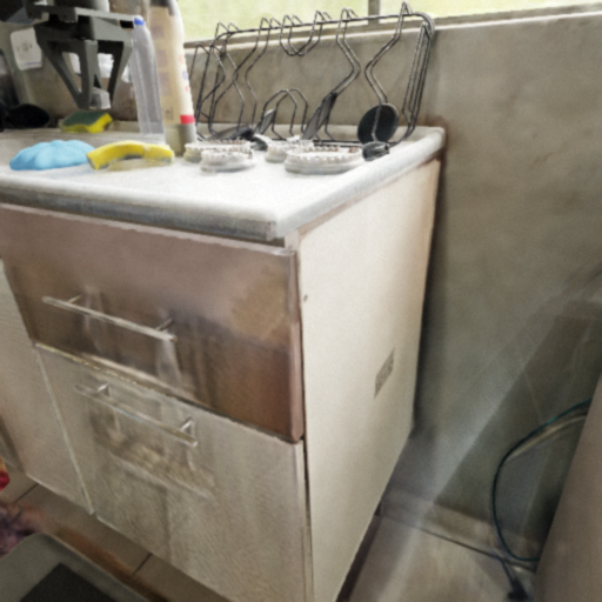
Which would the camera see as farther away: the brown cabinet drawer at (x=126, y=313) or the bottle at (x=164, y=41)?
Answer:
the bottle
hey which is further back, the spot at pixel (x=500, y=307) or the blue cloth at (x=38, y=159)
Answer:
the spot at pixel (x=500, y=307)
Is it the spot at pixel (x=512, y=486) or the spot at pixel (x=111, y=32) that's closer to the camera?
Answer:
the spot at pixel (x=111, y=32)
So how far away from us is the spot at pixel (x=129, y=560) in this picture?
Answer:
104.7 cm
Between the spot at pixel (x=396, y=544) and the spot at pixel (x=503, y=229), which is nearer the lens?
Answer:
the spot at pixel (x=503, y=229)
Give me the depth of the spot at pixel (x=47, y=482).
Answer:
88.7 cm
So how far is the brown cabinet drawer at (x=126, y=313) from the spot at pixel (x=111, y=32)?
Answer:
32.0 cm
